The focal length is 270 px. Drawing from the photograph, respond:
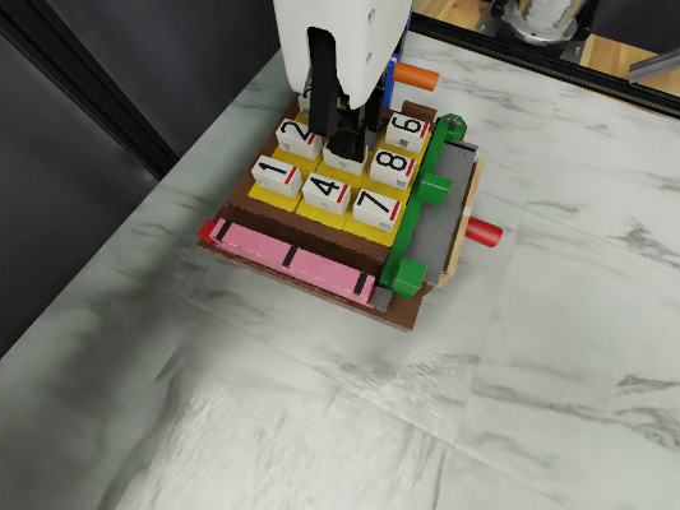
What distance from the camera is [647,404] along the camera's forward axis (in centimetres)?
27.0

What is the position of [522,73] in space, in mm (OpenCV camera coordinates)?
(314, -313, 447)

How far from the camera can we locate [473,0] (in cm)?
52.3

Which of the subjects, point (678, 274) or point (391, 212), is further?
point (678, 274)

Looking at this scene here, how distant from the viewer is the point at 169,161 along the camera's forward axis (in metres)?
0.387

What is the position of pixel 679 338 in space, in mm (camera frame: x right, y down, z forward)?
(395, 97, 292)

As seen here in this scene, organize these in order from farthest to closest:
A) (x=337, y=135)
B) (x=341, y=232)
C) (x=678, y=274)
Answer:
(x=678, y=274) > (x=341, y=232) > (x=337, y=135)

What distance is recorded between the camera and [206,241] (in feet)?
0.856

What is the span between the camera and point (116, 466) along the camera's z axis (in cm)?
27.3

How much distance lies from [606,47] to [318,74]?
2.176ft

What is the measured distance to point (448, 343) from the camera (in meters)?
0.300

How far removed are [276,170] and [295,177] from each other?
1.8cm

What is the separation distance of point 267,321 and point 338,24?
0.907 ft

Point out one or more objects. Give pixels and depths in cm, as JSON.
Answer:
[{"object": "tile", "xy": [375, 212], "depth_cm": 22.8}, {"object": "pin", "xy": [428, 78], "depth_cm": 25.3}, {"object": "long green bar", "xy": [424, 189], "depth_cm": 24.1}, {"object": "pink bar", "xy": [283, 262], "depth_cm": 21.7}]

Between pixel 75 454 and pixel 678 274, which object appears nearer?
pixel 75 454

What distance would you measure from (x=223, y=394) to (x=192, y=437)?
0.046m

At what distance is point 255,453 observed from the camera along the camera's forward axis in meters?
0.271

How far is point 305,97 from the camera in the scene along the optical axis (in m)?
0.276
